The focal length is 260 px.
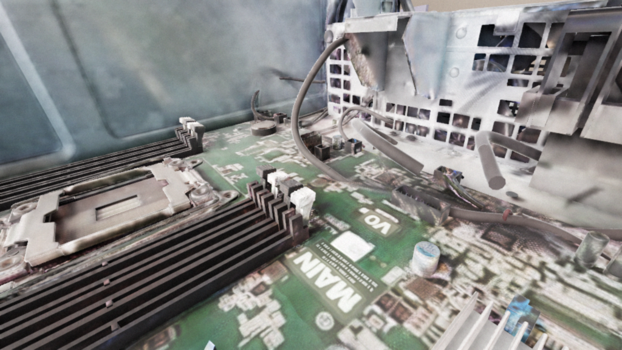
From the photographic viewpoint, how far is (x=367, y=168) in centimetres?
15.8

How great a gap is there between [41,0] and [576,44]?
0.280 meters

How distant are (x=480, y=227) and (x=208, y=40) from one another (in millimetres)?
228

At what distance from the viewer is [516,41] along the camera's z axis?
148mm

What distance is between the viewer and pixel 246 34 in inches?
9.06

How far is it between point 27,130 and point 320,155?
19.0cm

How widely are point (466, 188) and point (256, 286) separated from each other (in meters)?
0.112

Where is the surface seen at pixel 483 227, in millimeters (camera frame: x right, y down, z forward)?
(71, 22, 107)

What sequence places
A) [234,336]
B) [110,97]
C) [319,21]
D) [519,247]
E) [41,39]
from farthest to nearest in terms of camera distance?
[319,21], [110,97], [41,39], [519,247], [234,336]

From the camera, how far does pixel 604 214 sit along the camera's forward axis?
12.4cm

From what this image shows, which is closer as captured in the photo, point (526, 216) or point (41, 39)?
point (526, 216)

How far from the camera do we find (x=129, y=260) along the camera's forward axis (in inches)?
3.73

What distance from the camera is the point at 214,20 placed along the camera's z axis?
210mm

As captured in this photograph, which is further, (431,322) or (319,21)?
(319,21)

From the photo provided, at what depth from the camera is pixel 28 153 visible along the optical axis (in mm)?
172

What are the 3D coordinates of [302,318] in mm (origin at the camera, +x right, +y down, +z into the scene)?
(-3, 42, 77)

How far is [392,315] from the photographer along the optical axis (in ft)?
0.251

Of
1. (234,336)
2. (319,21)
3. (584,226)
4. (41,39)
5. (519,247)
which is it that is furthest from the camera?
(319,21)

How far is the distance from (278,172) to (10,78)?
17.9 centimetres

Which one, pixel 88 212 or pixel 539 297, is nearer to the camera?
pixel 539 297

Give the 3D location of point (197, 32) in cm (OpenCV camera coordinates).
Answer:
(-8.9, -11.2, 20.6)

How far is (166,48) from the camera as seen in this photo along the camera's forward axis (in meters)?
0.197

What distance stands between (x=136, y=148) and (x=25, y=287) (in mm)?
130
